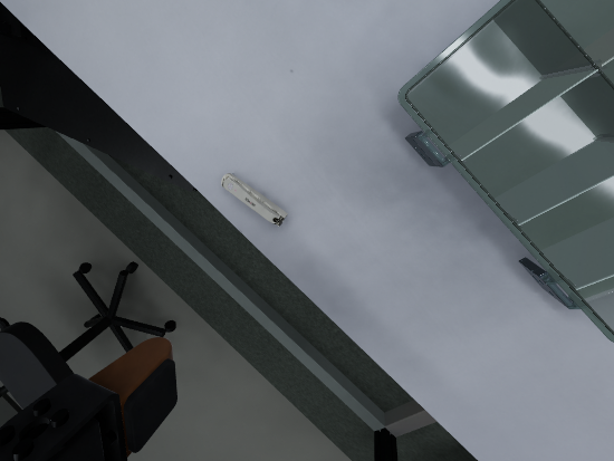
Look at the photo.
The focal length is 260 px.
Can you tell how far the point at (108, 55) is from the camera? I need it in inches. Return JSON.
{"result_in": 8.0}

Can you tell how far the point at (174, 23) is from the camera? I need it in inches. Return JSON.
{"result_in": 7.1}

Can you tell how far the point at (445, 378) is from the camera? I need it in inches. Return JSON.
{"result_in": 10.7}

Can you tell how far the point at (250, 366) is from the camera? I need it in inches. Return JSON.
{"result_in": 53.8}

Can you tell how far the point at (132, 73) is from the camera? I need it in inches. Return JSON.
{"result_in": 8.1}

Can you tell how far the point at (497, 363) is from the camera? I need it in inches. Return JSON.
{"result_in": 10.0}

what is distance of the point at (181, 26) to the camera
I need it in inches. Return JSON.
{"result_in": 7.1}

Please compute the straight-line distance between the point at (445, 378) and the point at (132, 73). I need it in inches. Return JSON.
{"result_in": 15.8}

